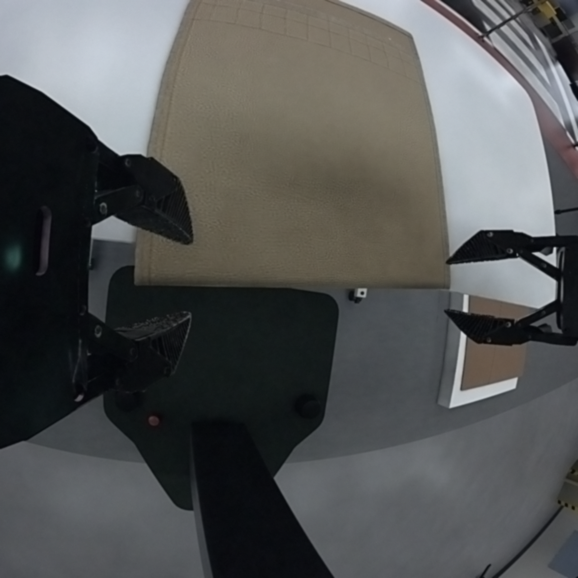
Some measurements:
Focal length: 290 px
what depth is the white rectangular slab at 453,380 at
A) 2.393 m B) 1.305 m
B) 1.305 m
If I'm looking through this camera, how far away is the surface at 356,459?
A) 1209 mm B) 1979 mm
A) 1209 mm
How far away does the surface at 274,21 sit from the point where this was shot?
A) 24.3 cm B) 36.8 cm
A) 24.3 cm
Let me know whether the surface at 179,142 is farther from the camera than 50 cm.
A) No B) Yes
A) No
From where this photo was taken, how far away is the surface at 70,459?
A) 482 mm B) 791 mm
B) 791 mm
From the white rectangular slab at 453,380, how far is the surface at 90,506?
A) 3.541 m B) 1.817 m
B) 1.817 m
